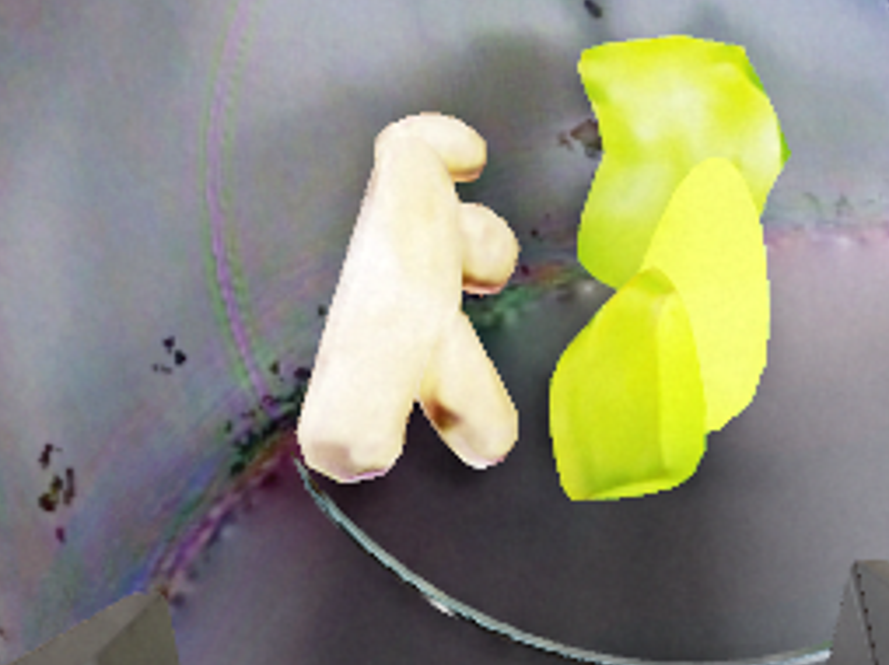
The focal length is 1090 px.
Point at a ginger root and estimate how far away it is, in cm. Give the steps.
Position in the image: (386, 281)
Endpoints: (407, 119), (407, 416)
Span in pixels = 416 - 119 = 297 px
Physical span ≈ 7.1 cm
Depth = focal length · physical span / span in pixels = 1090 · 7.1 / 297 = 26.1 cm
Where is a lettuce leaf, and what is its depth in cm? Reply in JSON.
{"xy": [642, 99], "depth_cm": 27.6}
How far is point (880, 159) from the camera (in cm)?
26.8
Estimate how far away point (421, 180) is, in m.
0.251
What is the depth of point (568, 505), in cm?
25.8
